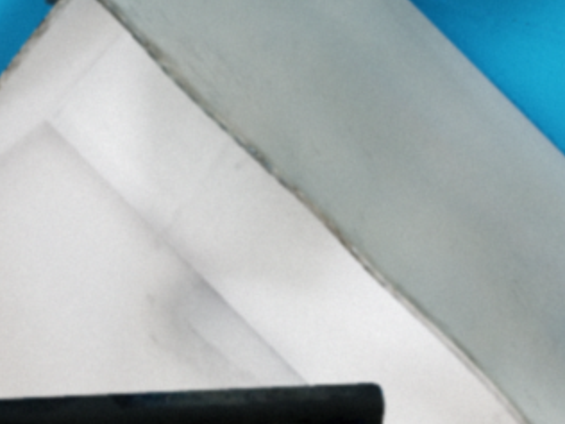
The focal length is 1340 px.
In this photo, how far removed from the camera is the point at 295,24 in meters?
0.25

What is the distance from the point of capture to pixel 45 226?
312 millimetres

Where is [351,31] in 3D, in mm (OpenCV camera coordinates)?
(14, -36, 264)

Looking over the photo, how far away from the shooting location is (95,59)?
31.7 cm

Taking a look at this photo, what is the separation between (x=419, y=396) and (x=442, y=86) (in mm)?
92

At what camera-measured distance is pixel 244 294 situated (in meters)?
0.34

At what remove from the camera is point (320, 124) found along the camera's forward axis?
0.23 meters

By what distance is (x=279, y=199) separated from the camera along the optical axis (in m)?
0.32

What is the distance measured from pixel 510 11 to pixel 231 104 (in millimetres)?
94

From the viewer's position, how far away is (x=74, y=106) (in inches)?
13.03

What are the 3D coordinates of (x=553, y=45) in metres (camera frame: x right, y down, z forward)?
(0.058, -0.036, 0.288)

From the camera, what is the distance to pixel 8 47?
33.8 cm

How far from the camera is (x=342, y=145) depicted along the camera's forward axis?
9.22 inches

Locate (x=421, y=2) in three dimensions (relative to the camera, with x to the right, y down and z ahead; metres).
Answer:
(0.030, -0.046, 0.294)
